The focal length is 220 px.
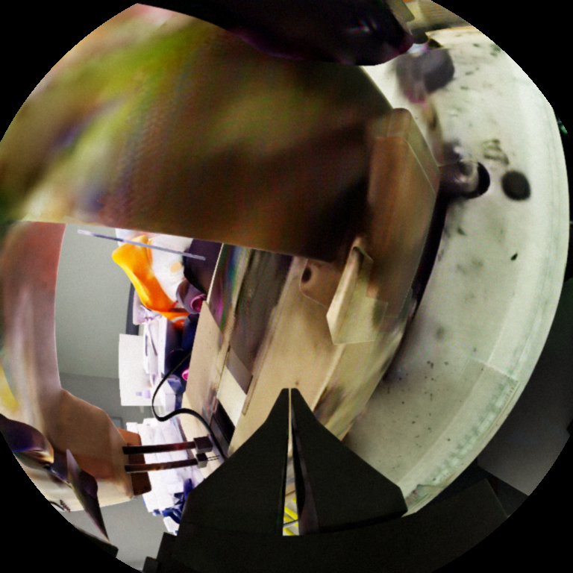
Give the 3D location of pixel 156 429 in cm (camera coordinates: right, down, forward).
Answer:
(-39.9, 43.8, 49.5)

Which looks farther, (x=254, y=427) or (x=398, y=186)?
(x=254, y=427)

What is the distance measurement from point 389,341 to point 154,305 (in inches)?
24.09

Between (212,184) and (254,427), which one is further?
(254,427)

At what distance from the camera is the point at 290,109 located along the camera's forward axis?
2.80 inches

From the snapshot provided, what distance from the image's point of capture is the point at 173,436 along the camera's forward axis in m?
0.471

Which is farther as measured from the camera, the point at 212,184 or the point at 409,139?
the point at 409,139

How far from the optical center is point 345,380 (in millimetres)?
122

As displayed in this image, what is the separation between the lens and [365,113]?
0.306 feet

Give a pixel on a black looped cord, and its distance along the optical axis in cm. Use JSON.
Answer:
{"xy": [204, 422], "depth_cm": 22.6}

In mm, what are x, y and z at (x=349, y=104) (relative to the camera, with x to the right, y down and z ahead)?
(33, -96, 85)

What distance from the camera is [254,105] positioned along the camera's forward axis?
63mm

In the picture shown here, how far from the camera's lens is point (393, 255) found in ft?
0.356

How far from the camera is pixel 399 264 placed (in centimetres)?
11.7

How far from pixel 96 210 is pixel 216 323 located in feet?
0.624

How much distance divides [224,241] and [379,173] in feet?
0.284

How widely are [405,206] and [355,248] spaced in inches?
1.62

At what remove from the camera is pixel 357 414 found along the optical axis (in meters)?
0.170
